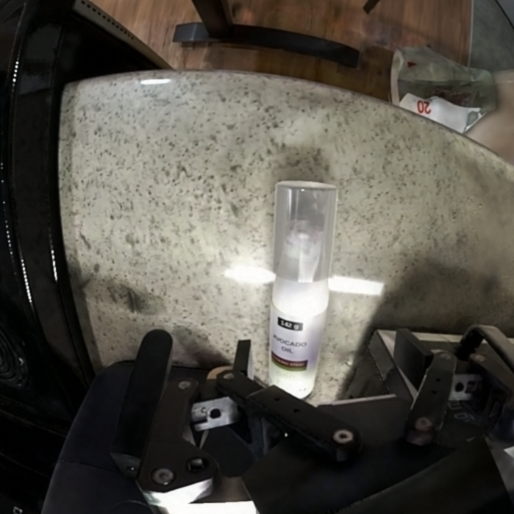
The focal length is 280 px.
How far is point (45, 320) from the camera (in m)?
0.23
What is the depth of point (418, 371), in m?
0.13
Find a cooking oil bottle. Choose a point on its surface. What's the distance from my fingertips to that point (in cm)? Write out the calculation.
Where the fingertips would meet: pixel (322, 342), depth: about 17.2 cm
Cooking oil bottle: pixel (295, 257), depth: about 21.8 cm
Ahead = object depth - fingertip depth = 21.8 - 17.2 = 4.6 cm
Right of the fingertips: about -1.3 cm
Down from the fingertips: about -6.0 cm
Total distance = sqrt(ahead^2 + right^2 + down^2) = sqrt(4.6^2 + (-1.3)^2 + (-6.0)^2) = 7.7 cm
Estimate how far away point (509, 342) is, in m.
0.22
